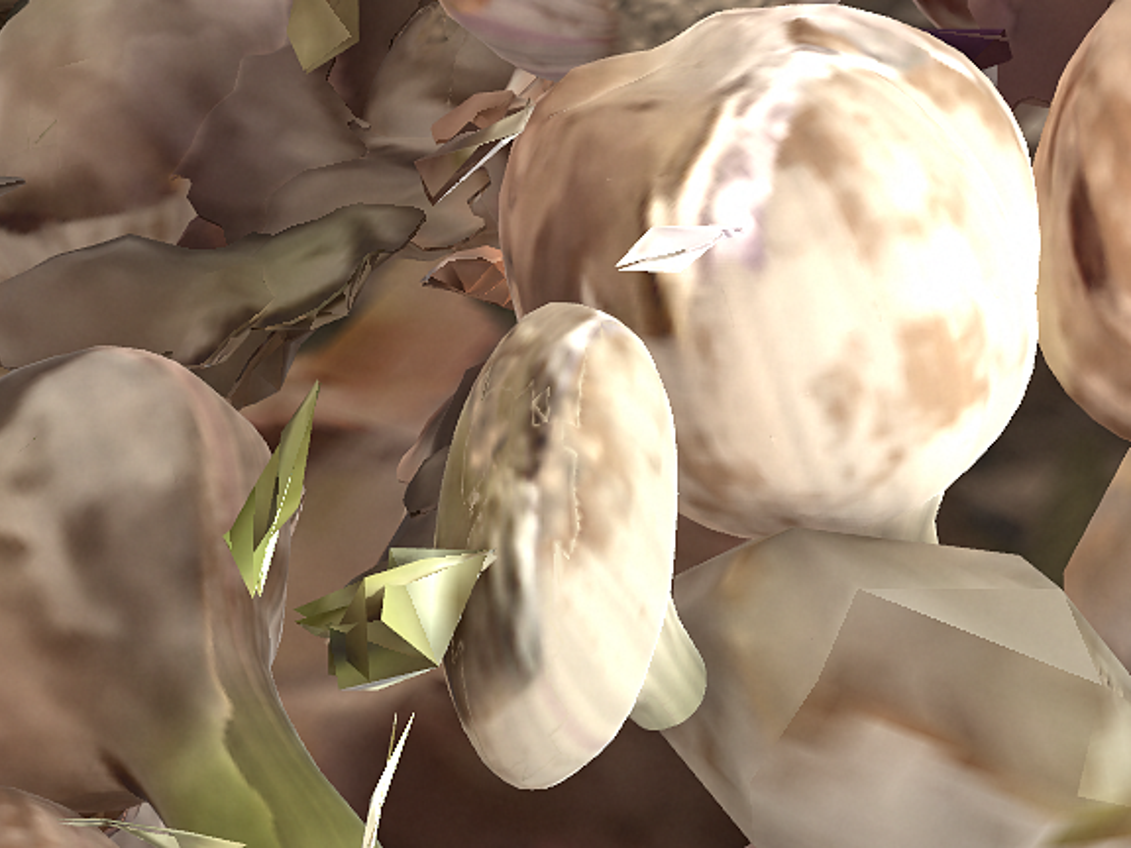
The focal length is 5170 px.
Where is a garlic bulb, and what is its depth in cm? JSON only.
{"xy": [527, 668], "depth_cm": 44.4}
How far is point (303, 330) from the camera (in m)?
0.558
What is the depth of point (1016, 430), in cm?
55.9
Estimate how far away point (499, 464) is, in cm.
44.5
